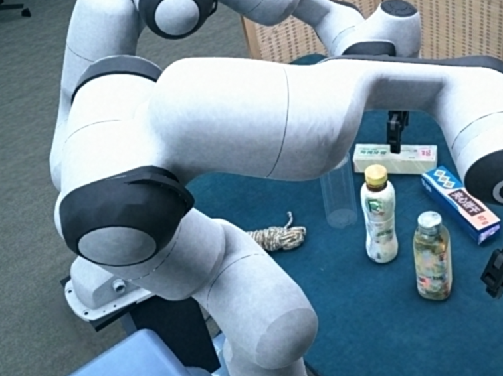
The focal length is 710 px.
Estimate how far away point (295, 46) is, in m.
2.115
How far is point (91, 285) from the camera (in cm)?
136.6
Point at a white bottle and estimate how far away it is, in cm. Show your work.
Location: (383, 203)
Endpoints: (365, 221), (394, 219)
Apparent span = √((394 − 365)² + (221 − 219)²) = 29 px
True span ≈ 5.6 cm
Distance = focal length × true span ÷ apparent span = 710 × 5.6 ÷ 29 = 137.1 cm
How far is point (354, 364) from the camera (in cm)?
123.8
